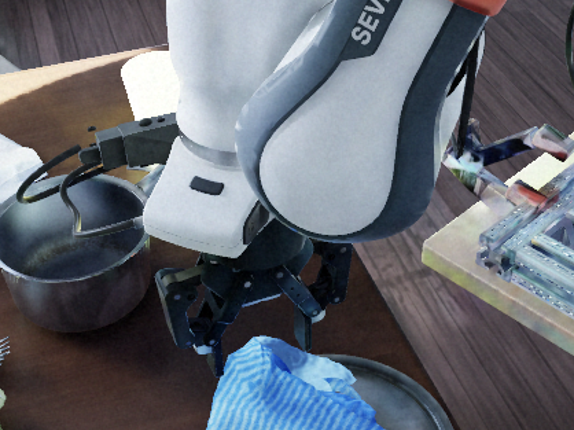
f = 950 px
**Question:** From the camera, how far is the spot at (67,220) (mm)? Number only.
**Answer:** 925

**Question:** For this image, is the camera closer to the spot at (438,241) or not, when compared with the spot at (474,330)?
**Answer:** yep

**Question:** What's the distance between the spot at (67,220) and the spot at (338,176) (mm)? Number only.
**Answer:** 546

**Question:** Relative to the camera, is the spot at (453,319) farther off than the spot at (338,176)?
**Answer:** yep

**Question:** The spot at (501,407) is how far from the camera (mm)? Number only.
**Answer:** 1731

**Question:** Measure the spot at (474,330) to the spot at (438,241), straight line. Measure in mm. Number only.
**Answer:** 1006

